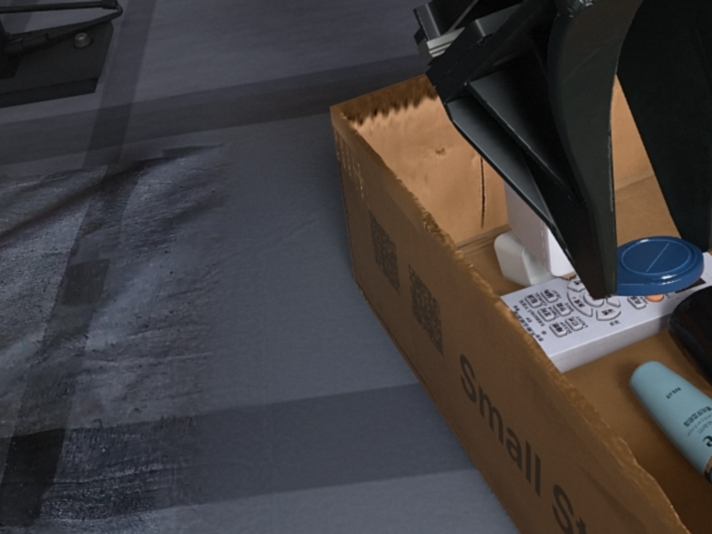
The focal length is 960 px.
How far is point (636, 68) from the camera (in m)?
0.301
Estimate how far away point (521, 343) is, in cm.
32.7
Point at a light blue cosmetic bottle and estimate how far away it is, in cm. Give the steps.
Location: (666, 390)
Edge pixels: (666, 435), (707, 396)
Size in the image = √((707 − 666)² + (435 − 396)²) = 57 px
Physical size ≈ 2.4 cm
Distance from the camera = focal length × physical size / size in the image = 960 × 2.4 / 57 = 40.4 cm
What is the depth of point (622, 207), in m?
0.540
